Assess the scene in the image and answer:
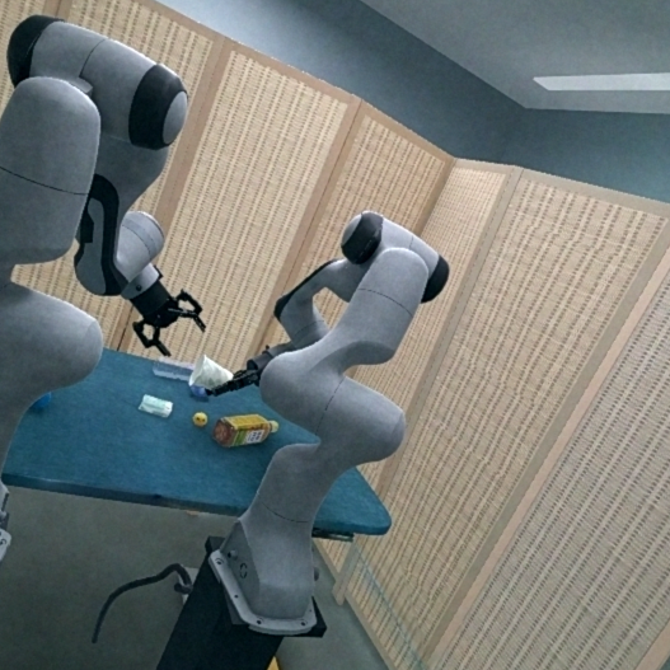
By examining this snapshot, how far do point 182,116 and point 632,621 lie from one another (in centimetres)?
146.3

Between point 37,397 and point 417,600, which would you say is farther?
point 417,600

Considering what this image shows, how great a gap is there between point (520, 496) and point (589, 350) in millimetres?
468

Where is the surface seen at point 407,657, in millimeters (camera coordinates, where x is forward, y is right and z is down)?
(1894, 240, 1073)

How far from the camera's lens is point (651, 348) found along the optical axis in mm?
1498

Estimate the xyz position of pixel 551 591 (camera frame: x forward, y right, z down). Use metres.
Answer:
(1.552, 0.583, 0.693)

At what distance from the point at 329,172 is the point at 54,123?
148.6cm

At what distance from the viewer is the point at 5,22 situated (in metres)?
1.797

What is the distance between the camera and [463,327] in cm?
200.8

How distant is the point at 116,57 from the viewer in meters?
0.676

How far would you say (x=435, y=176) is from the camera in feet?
7.646

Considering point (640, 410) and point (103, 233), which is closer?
point (103, 233)

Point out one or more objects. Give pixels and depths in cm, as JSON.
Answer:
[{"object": "yellow drink bottle", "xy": [230, 431], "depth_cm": 139.6}]

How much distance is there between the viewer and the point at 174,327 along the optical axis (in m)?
2.180

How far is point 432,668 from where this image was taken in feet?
5.898

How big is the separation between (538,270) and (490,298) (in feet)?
0.618

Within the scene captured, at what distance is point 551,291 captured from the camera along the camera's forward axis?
1.767 m

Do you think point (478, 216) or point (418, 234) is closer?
point (478, 216)
